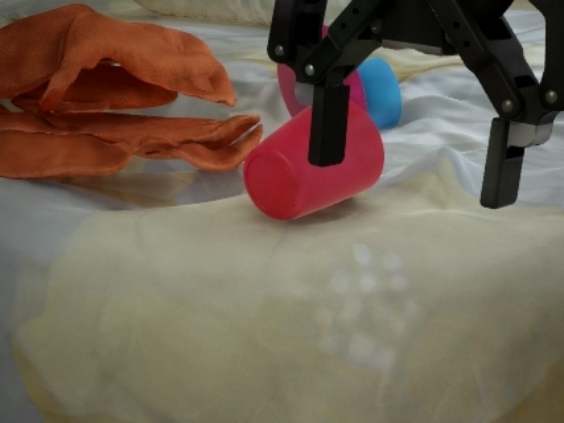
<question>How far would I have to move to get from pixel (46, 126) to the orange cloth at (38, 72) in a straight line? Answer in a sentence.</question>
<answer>The distance separating pixel (46, 126) and the orange cloth at (38, 72) is roughly 60 mm.</answer>
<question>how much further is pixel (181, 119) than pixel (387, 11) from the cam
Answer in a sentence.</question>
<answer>Along the optical axis, pixel (181, 119) is offset behind pixel (387, 11) by 578 mm.</answer>
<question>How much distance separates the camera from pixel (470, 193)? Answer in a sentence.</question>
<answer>From the lens, pixel (470, 193) is about 843 mm away.</answer>
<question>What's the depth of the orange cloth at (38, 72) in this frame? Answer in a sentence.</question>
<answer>From the viewpoint of this photo, the orange cloth at (38, 72) is 984 mm away.</answer>
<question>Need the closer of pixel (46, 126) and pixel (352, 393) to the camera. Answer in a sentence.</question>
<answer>Out of pixel (46, 126) and pixel (352, 393), closest to the camera is pixel (352, 393).</answer>
